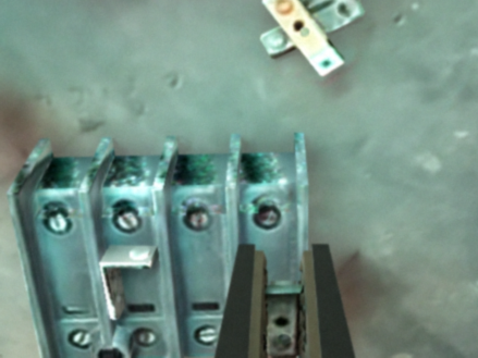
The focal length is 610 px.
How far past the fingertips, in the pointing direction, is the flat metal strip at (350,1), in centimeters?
4.8 cm
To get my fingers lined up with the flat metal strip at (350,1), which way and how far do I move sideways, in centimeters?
1.9 cm to the right
